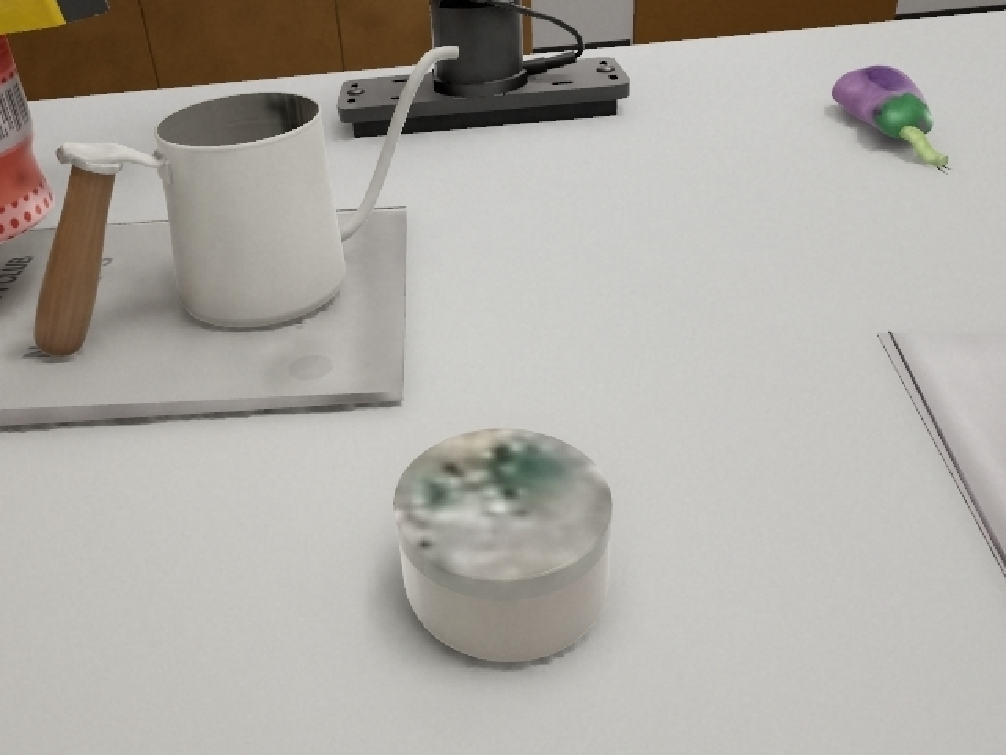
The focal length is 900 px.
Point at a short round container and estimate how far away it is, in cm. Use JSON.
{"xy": [511, 626], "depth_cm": 23.3}
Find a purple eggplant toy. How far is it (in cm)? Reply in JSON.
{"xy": [901, 118], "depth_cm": 50.4}
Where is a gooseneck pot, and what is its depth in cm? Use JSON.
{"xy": [231, 243], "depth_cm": 37.2}
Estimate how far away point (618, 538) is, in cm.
27.8
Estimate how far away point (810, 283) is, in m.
0.40
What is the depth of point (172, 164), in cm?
36.8
